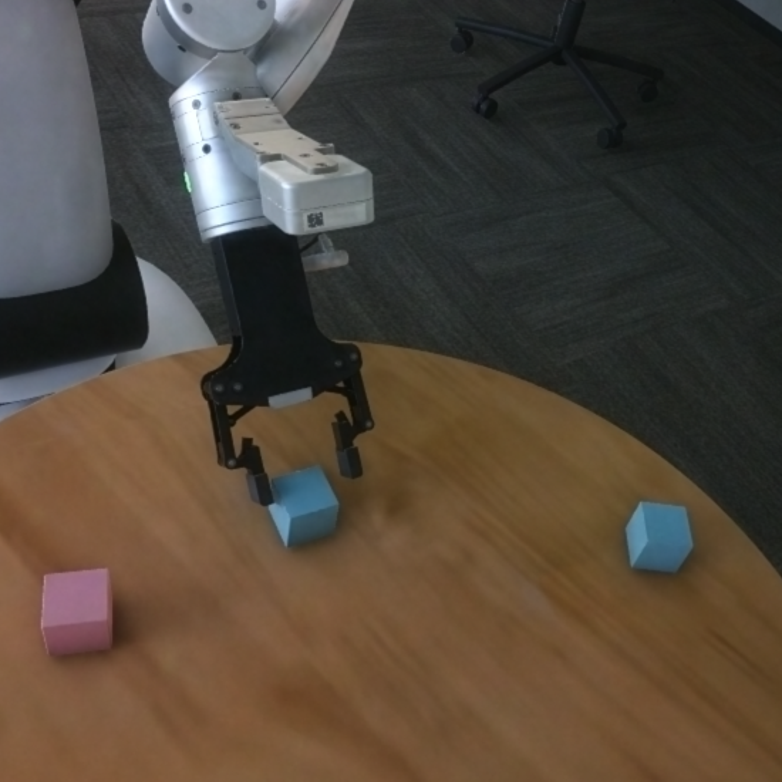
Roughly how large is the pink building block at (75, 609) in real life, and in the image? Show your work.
True span: about 4.1 cm
Edge pixels: (72, 571), (80, 652)
Span in pixels = sqrt((80 - 72)^2 + (652 - 571)^2) = 81 px
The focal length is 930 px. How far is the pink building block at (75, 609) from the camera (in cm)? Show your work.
Depth = focal length * true span / span in pixels = 930 * 4.1 / 81 = 47.1 cm
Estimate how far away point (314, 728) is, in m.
0.47
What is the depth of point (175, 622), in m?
0.50
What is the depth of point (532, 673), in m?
0.52
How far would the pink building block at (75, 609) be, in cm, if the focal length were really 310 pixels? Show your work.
Depth = focal length * true span / span in pixels = 310 * 4.1 / 81 = 15.7 cm
